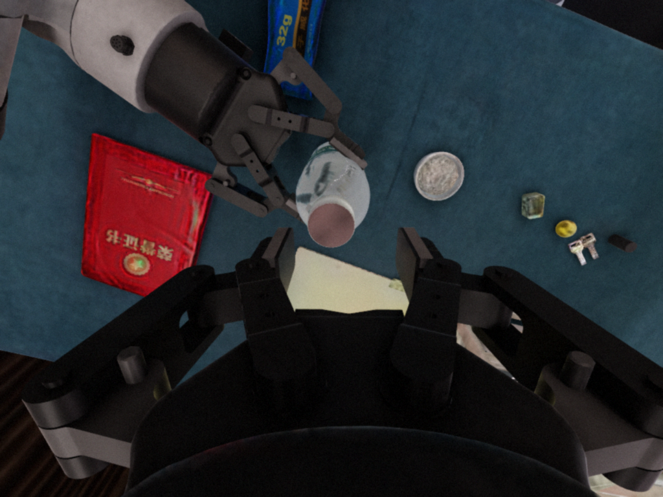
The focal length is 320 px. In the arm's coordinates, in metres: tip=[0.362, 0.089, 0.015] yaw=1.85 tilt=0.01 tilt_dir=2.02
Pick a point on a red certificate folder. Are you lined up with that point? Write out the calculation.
Red certificate folder: pixel (123, 187)
Spot straight below the gripper: (343, 220)
Error right in the image ~ -0.282 m
Error up in the image ~ -0.029 m (as if seen from straight overhead; perspective puts the point's pixel above the landing spot)
Image right, in the arm's axes = (cos(yaw), sin(yaw)) = (cos(1.85), sin(1.85)) = (-0.276, 0.961)
Image up, in the arm's axes = (-sin(yaw), cos(yaw)) = (-0.961, -0.276)
Move = error right * image right + error up * image up = -0.282 * (-0.276, 0.961) + (-0.029) * (-0.961, -0.276) = (0.106, -0.263) m
Goal = tip + move = (0.362, 0.089) + (0.106, -0.263) = (0.468, -0.174) m
Length of the move = sqrt(0.106**2 + (-0.263)**2) = 0.284 m
Lined up (within 0.02 m)? 0.284 >= 0.02, so no
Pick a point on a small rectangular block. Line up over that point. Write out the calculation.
Small rectangular block: pixel (530, 207)
Spot straight below the gripper: (343, 220)
Error right in the image ~ 0.242 m
Error up in the image ~ -0.057 m (as if seen from straight overhead; perspective puts the point's pixel above the landing spot)
Image right, in the arm's axes = (cos(yaw), sin(yaw)) = (cos(1.85), sin(1.85)) = (-0.276, 0.961)
Image up, in the arm's axes = (-sin(yaw), cos(yaw)) = (-0.961, -0.276)
Move = error right * image right + error up * image up = 0.242 * (-0.276, 0.961) + (-0.057) * (-0.961, -0.276) = (-0.012, 0.248) m
Goal = tip + move = (0.362, 0.089) + (-0.012, 0.248) = (0.350, 0.337) m
Length of the move = sqrt((-0.012)**2 + 0.248**2) = 0.248 m
Lined up to begin with (within 0.02 m)? 0.248 >= 0.02, so no
